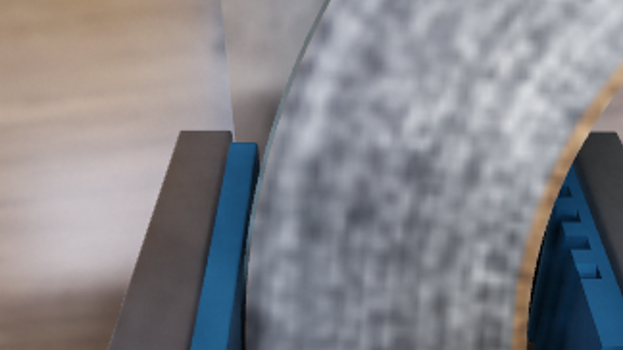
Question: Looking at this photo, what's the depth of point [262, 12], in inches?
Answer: Maybe 5.0 inches.

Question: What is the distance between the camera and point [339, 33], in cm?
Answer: Looks like 7.2 centimeters.

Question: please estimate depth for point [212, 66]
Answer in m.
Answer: Roughly 0.129 meters.

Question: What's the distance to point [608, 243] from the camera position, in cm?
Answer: Somewhere near 7.5 centimeters.

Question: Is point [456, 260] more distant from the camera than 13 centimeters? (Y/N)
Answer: N.

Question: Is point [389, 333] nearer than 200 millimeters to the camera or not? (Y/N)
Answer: Y.

